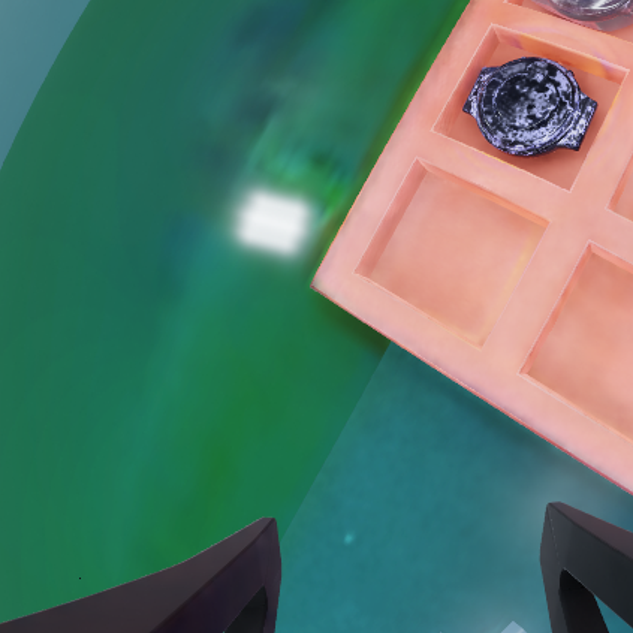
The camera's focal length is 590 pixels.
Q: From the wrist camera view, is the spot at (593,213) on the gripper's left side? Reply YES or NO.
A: NO
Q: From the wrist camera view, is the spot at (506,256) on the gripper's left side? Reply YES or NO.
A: NO
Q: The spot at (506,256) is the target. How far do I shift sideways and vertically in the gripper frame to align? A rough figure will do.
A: Shift 4 centimeters to the right and 3 centimeters up.
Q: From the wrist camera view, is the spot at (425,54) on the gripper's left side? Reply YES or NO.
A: NO
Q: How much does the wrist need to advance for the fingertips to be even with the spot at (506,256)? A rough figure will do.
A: 14 centimeters in the pointing direction.
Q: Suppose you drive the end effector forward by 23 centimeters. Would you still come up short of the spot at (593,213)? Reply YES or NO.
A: NO
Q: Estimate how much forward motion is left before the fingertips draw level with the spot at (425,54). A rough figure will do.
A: Approx. 21 centimeters.
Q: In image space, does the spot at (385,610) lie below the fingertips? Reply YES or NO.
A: YES.
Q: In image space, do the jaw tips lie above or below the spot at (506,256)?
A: The jaw tips appear below the spot at (506,256) in the shot.
